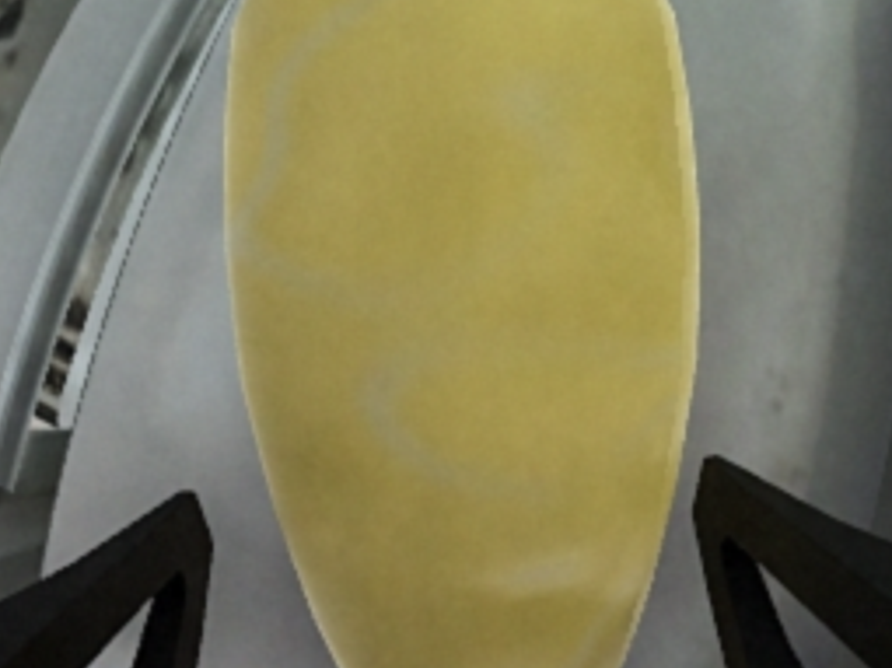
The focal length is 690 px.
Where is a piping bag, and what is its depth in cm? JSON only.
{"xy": [508, 75], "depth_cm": 7.2}
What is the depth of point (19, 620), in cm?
6.5
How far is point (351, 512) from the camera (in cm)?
8.3
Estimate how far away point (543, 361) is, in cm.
7.6
